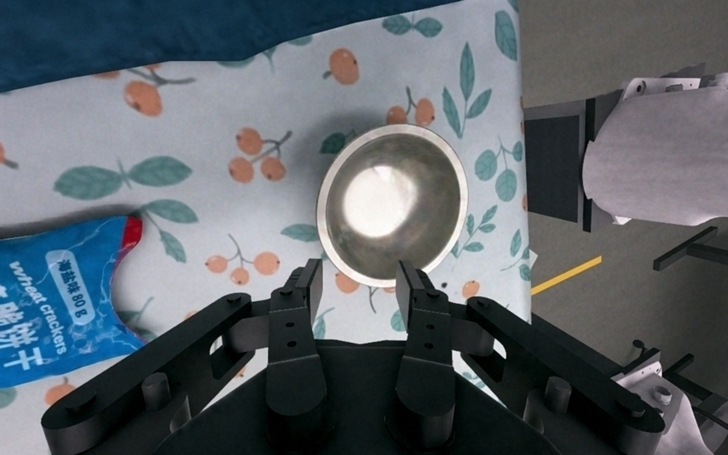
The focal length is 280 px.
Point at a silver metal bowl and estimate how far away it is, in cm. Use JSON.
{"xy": [418, 212], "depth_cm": 28.2}
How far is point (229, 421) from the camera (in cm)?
6.0
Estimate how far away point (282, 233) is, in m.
0.249
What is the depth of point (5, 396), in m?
0.211
